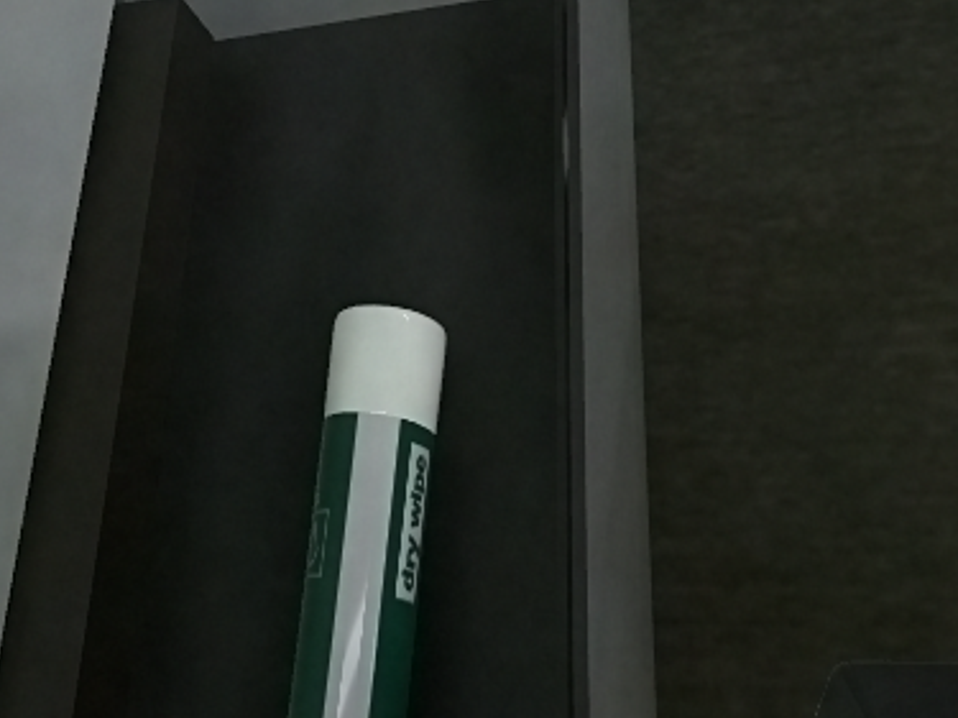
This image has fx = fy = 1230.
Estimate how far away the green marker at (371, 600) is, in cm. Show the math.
Actual span: about 1.5 cm
Edges: (304, 593), (416, 606)
Apparent span = sqrt((416 - 304)^2 + (606 - 593)^2) = 113 px
Depth = focal length * actual span / apparent span = 1230 * 1.5 / 113 = 16.3 cm
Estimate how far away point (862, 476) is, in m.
1.01
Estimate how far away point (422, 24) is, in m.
0.22
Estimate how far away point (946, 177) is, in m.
1.10
